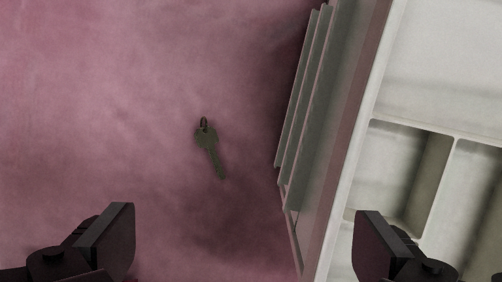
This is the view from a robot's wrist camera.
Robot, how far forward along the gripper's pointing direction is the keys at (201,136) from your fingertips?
276 mm ahead.
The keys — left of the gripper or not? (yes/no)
Yes
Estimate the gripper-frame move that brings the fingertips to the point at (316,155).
Measured from the fingertips in the gripper's own frame, the point at (316,155) lies 51 mm to the right, 13 mm down and 161 mm forward.
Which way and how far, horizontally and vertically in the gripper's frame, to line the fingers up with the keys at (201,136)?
Go 46 mm to the left and 23 mm down.
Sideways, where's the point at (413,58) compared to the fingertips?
86 mm to the right or so.
